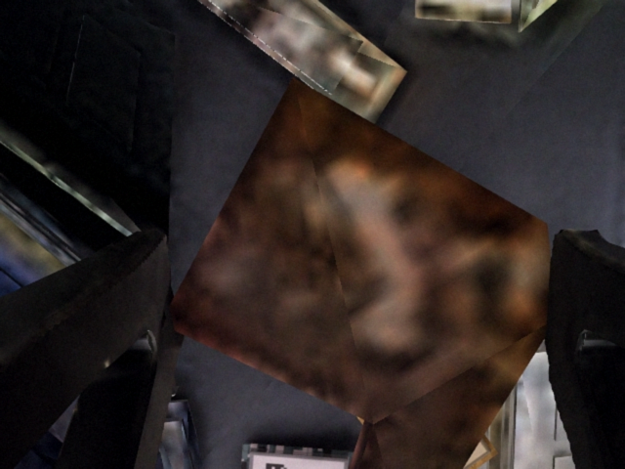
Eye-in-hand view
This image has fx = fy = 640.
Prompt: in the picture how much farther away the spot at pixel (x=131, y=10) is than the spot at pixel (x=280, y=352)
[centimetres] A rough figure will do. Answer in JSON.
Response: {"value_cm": 3}

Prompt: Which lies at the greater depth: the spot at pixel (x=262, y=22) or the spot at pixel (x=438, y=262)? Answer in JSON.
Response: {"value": "spot at pixel (x=262, y=22)"}

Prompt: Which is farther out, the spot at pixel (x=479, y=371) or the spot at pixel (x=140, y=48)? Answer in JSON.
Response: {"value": "spot at pixel (x=140, y=48)"}

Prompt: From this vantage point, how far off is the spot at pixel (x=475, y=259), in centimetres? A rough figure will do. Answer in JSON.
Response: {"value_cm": 8}

